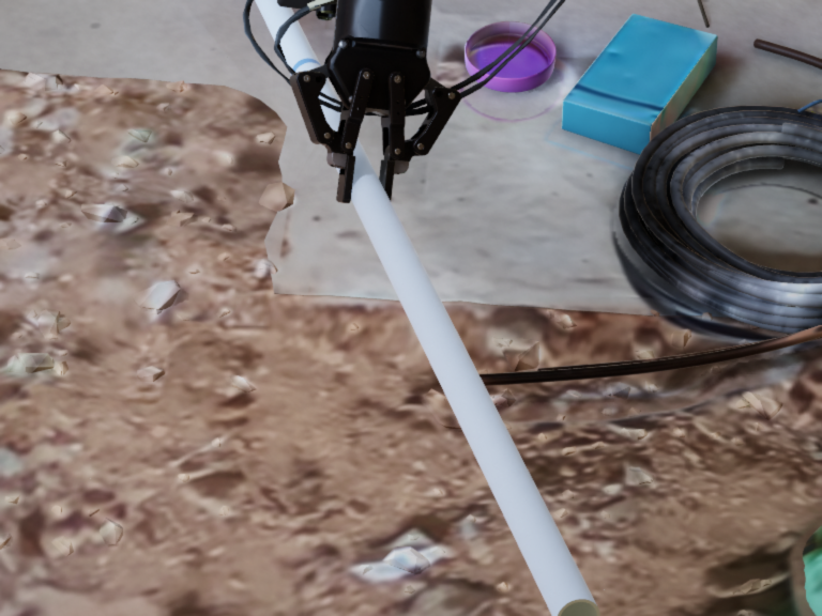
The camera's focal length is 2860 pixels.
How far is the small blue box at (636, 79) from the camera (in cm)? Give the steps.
Actual size ≈ 9.6 cm
Edges: (601, 51), (679, 114)
Apparent size = √((679 − 601)² + (114 − 51)²) = 100 px
Depth = focal length × actual size ÷ apparent size = 2860 × 9.6 ÷ 100 = 274.6 cm
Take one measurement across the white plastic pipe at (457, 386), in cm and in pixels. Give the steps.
Actual size ≈ 2.7 cm
Edges: (445, 393), (479, 376)
Apparent size = √((479 − 445)² + (393 − 376)²) = 38 px
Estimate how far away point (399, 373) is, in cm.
240.4
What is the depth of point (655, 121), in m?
2.58
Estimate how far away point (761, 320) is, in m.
2.41
